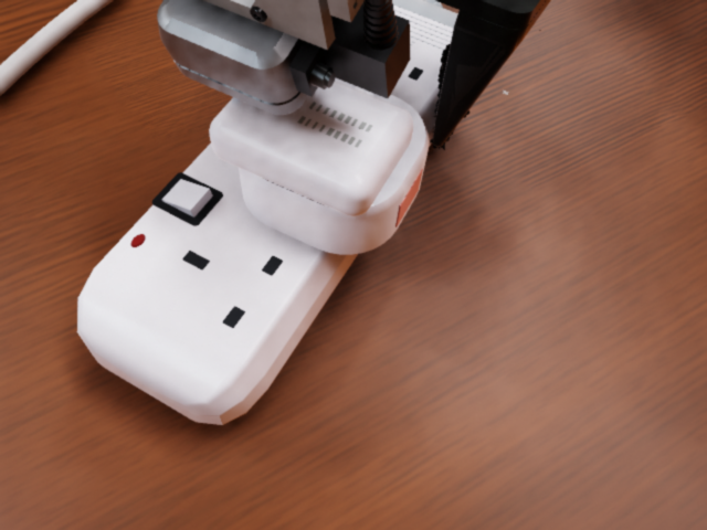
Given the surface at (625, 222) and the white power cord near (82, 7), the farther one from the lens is the white power cord near (82, 7).
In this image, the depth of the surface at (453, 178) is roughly 272 mm.
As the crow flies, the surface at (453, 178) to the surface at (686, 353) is 113 mm.
